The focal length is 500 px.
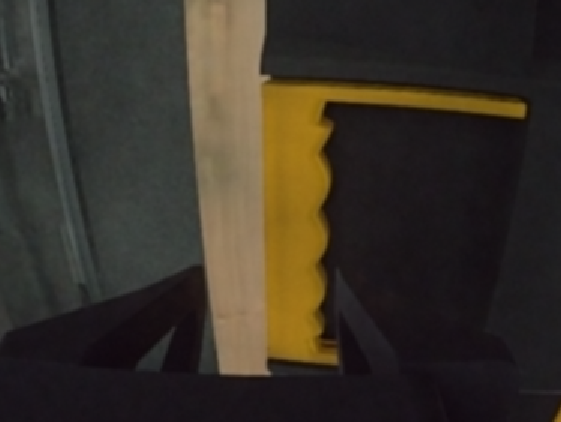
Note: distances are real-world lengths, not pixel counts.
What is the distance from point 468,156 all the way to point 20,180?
144.2cm

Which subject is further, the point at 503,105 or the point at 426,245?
the point at 426,245

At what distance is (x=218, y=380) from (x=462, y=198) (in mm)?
129

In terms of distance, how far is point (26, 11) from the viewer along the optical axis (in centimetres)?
111.6

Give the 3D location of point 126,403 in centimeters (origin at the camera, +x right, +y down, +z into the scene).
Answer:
(-2.1, 2.6, 6.2)

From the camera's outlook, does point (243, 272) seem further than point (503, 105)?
Yes

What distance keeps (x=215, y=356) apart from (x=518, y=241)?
4.659ft

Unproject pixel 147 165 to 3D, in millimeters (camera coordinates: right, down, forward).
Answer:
(-338, -116, 1241)

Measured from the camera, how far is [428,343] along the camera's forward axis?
7.1cm

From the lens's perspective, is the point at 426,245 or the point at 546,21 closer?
the point at 546,21

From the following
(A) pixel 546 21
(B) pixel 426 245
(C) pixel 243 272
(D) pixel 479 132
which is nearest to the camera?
(A) pixel 546 21

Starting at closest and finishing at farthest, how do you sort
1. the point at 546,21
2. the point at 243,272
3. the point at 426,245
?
the point at 546,21
the point at 426,245
the point at 243,272

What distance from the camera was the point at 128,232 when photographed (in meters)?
1.338

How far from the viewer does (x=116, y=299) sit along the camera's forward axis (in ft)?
0.326

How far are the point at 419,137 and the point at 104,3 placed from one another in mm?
1134

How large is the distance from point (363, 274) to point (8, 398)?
0.145 meters

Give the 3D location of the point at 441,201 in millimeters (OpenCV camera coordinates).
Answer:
(57, -3, 170)

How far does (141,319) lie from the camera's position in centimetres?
9.1

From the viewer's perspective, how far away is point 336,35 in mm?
143

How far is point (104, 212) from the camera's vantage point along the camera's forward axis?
1.326 m

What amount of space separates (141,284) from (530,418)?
1324mm

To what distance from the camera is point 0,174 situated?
1.342 metres

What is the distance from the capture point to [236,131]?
51.3 cm
